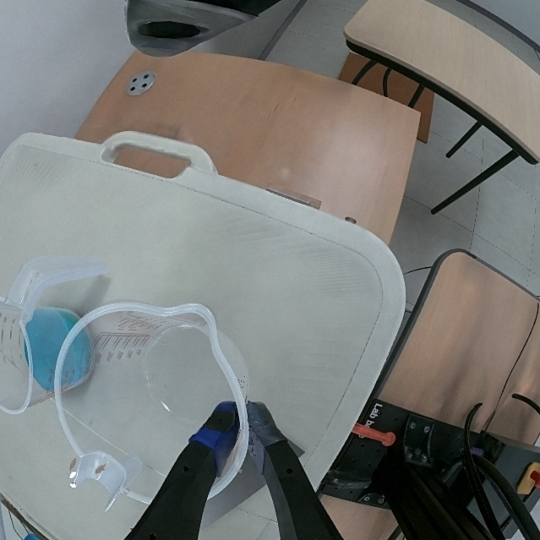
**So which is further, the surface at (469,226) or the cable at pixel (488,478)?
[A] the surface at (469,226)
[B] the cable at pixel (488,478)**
A

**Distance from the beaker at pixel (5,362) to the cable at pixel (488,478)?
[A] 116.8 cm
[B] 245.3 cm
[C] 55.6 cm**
C

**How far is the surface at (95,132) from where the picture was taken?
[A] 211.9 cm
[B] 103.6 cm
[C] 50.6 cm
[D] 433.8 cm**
C

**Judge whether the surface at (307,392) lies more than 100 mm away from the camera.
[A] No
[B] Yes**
B

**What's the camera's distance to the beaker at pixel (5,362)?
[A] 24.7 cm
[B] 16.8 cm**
B

